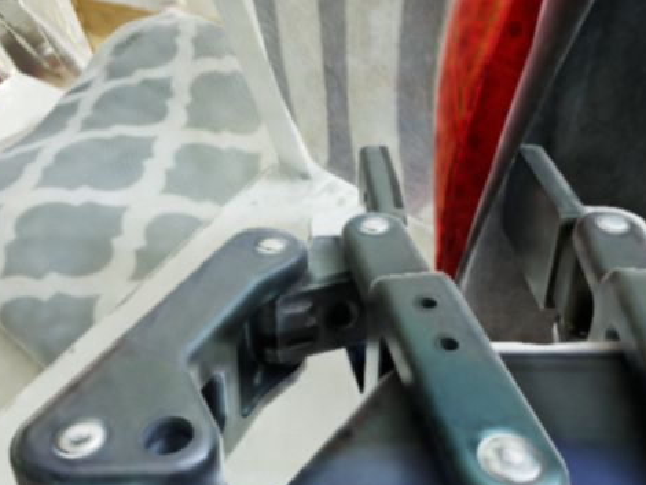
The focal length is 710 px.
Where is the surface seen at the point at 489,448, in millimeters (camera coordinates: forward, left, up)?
(73, -17, -21)

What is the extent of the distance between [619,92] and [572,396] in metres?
0.103

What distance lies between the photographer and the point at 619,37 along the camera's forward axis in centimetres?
16.5

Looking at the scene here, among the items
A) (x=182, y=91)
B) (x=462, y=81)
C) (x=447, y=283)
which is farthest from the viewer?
(x=182, y=91)

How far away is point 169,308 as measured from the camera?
0.340ft

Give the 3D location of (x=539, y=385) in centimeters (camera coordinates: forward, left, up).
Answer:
(9.3, -2.9, -1.9)

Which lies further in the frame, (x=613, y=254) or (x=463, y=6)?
(x=463, y=6)

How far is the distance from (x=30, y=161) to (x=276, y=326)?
23.79 inches

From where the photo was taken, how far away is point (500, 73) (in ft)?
0.619

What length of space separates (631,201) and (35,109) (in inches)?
65.22

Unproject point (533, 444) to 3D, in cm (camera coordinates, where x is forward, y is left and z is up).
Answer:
(7.4, -2.2, -2.1)

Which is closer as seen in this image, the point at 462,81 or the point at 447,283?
the point at 447,283

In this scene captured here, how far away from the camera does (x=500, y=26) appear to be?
15.4cm

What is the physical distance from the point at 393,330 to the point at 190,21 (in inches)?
29.95

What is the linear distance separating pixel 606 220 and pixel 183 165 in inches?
22.24

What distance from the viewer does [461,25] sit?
0.546 feet

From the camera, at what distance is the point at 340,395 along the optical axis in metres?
0.374

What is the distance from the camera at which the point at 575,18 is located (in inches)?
5.61

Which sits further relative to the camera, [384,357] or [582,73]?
[582,73]

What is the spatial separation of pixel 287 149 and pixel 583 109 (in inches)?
11.82

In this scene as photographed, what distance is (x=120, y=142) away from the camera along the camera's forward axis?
2.177ft

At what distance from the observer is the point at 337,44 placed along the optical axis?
277 mm

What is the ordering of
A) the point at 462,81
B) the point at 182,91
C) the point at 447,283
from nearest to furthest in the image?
the point at 447,283 < the point at 462,81 < the point at 182,91
